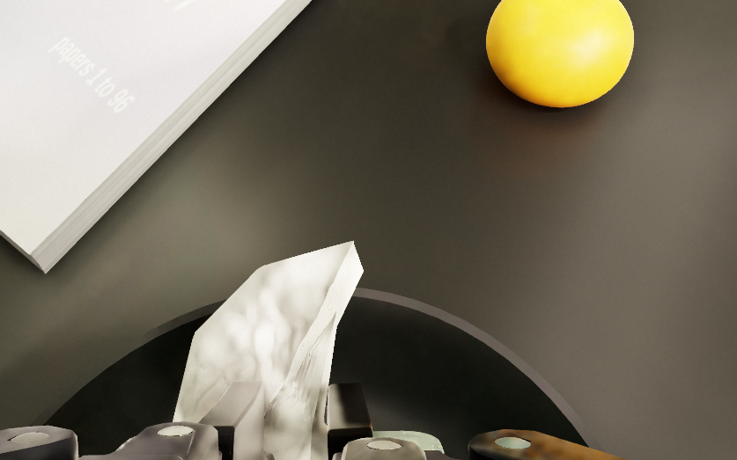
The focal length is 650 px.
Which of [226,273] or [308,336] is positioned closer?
[308,336]

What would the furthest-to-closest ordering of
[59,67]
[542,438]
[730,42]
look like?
1. [730,42]
2. [59,67]
3. [542,438]

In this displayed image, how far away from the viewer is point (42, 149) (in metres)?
0.313

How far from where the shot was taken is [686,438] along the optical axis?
0.266 m

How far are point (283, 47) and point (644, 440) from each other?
277 millimetres

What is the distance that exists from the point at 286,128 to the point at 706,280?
21.8cm

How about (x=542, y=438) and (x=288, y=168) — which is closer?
(x=542, y=438)

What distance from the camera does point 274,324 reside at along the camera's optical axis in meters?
0.144

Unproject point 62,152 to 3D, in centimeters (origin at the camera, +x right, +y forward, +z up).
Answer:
(-15.1, 31.2, 3.8)

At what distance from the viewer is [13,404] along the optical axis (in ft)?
0.875

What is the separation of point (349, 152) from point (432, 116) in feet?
0.171

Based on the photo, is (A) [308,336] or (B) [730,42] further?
(B) [730,42]

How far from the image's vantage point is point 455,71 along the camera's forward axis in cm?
37.3

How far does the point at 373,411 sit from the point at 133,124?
0.194m

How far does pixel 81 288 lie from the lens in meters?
0.296

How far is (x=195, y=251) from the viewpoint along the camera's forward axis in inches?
12.09

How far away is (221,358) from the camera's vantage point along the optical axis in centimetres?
15.4

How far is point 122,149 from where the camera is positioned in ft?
1.030

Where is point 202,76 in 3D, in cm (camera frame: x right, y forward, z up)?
(-8.8, 34.1, 8.2)

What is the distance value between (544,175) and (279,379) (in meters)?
0.229

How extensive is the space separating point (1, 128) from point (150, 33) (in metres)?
0.095

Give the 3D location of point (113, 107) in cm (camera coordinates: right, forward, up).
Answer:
(-13.2, 32.8, 6.3)

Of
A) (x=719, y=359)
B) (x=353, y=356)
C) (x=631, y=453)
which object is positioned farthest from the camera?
(x=719, y=359)
